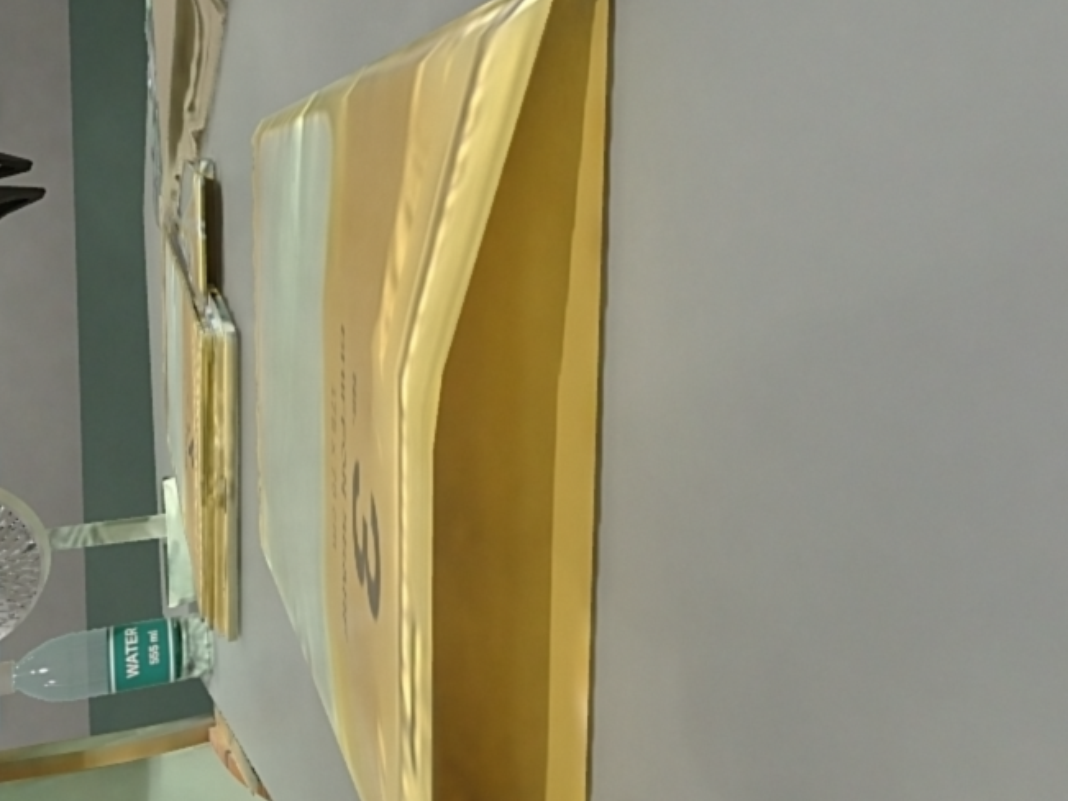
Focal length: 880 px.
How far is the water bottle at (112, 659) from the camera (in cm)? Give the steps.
Physical size ≈ 6.3 cm
Edge pixels: (107, 627), (117, 692)
Size in pixels = sqrt((117 - 107)^2 + (692 - 627)^2) = 66 px
Distance = focal length * physical size / size in pixels = 880 * 6.3 / 66 = 84.0 cm
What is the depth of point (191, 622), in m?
0.889
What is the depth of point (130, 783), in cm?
87.1
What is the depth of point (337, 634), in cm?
27.3
